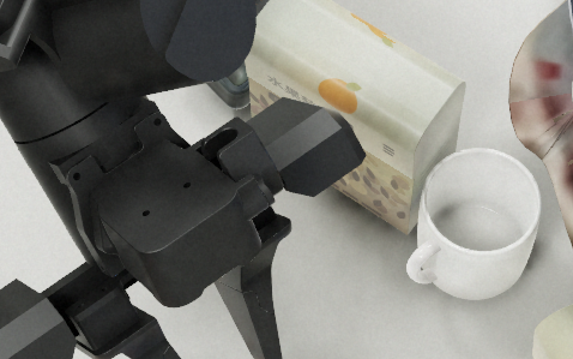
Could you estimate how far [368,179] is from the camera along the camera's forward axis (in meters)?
1.150

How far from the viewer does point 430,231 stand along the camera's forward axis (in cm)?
111.5

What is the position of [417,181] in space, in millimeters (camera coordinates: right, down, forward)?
(65, 1, 1126)

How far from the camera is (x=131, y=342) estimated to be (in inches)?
36.65

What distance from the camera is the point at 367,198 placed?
1170 millimetres

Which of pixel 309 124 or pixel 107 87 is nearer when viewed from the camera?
pixel 107 87

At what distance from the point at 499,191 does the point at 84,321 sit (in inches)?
12.11

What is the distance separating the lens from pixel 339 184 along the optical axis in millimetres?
1178

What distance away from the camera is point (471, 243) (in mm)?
1171

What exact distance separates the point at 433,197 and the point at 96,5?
1.123 feet

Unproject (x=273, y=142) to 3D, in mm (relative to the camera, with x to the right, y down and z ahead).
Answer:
(-5, -16, 950)

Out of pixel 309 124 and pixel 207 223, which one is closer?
pixel 207 223

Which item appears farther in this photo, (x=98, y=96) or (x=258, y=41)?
(x=258, y=41)

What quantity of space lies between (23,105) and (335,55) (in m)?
0.226

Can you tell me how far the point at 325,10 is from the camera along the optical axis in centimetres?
110.4

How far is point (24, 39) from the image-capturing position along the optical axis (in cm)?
86.4

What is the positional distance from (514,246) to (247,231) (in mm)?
254
